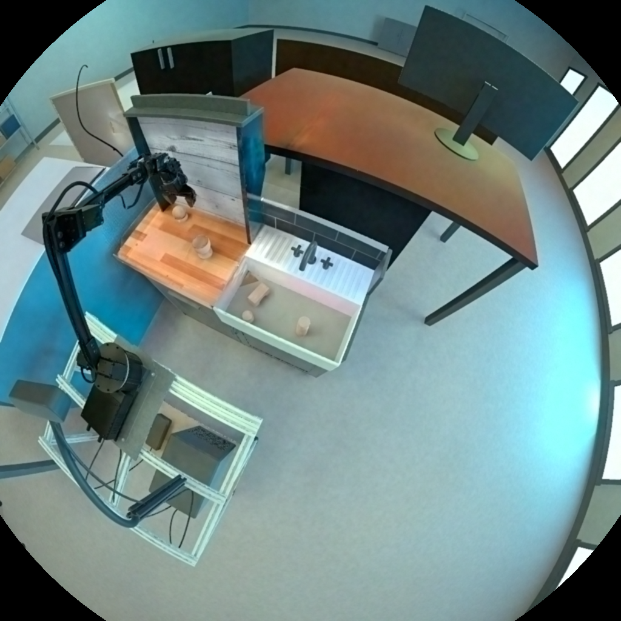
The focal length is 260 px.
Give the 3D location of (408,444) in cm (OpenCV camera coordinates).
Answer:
(46.2, 63.0, 103.4)

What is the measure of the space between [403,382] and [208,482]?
36.92 inches

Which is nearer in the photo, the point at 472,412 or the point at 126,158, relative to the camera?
the point at 126,158

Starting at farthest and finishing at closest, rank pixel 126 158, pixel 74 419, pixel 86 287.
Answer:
pixel 74 419
pixel 86 287
pixel 126 158

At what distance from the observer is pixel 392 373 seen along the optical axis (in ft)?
3.753

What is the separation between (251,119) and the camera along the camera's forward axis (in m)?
0.354

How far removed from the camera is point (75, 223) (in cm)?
21.5

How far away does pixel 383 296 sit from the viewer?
4.177ft

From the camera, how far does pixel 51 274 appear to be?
1.470ft

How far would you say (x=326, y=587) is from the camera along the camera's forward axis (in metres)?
0.728

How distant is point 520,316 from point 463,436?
3.079 feet

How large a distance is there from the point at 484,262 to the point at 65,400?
6.476 ft

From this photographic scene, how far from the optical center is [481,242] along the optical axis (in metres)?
1.521

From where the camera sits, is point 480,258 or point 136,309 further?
point 480,258

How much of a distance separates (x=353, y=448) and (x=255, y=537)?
632mm

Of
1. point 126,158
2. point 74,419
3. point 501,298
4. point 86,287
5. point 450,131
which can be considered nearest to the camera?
point 126,158

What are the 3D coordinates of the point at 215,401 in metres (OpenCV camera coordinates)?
(-0.193, 0.185, 0.475)

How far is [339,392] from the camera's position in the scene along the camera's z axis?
109.0cm

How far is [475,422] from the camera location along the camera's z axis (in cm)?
109.3

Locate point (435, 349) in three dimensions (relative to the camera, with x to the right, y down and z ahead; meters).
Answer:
(0.644, 0.199, 1.208)

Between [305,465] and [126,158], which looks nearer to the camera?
[126,158]

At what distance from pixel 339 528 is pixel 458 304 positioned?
1142 mm

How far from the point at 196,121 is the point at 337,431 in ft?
3.840
